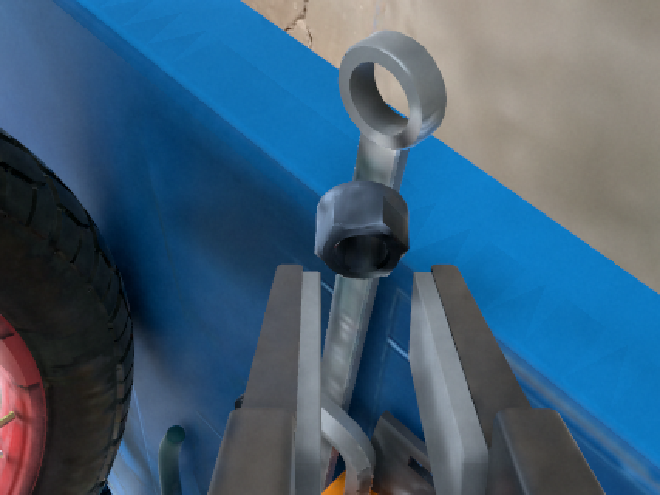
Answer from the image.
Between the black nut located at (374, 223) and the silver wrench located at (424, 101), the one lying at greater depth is the silver wrench.
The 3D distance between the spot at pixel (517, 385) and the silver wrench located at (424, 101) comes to 6.4 cm.
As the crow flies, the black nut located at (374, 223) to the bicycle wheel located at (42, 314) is 22.7 cm.
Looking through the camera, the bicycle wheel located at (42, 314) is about 30.4 cm away.
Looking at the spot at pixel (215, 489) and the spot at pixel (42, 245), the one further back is the spot at pixel (42, 245).
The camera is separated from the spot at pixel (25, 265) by 27.9 cm.
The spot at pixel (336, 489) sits 27.1 cm from the camera.
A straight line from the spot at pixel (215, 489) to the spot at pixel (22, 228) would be 22.3 cm long.
